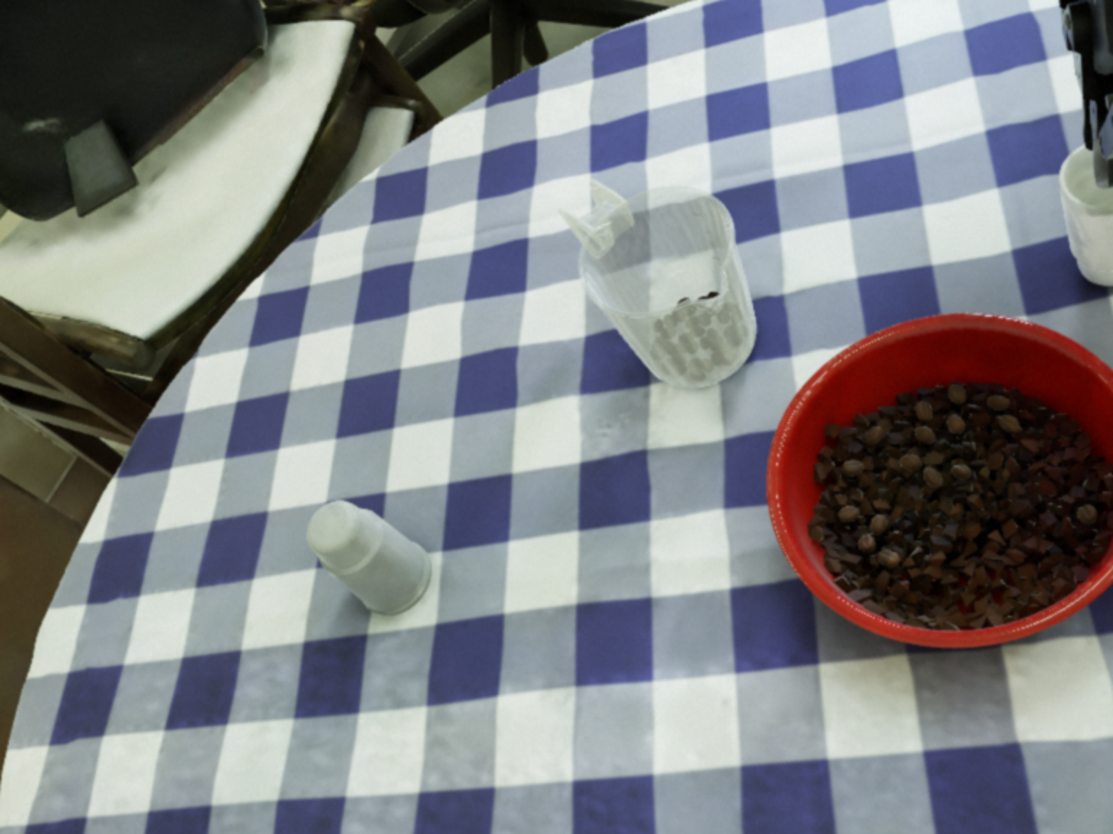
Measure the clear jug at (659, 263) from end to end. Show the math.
Actual size ≈ 10.8 cm
Edge pixels: (638, 193), (698, 387)
Size in the image = √((698 − 638)² + (387 − 193)²) = 203 px
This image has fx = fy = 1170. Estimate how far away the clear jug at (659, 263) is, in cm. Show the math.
Depth = focal length × actual size ÷ size in the image = 1170 × 10.8 ÷ 203 = 62.2 cm
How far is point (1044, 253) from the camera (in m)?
0.611
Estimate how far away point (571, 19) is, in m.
1.829
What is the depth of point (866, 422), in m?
0.565
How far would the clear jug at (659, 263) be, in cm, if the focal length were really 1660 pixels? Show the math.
Depth = focal length × actual size ÷ size in the image = 1660 × 10.8 ÷ 203 = 88.3 cm
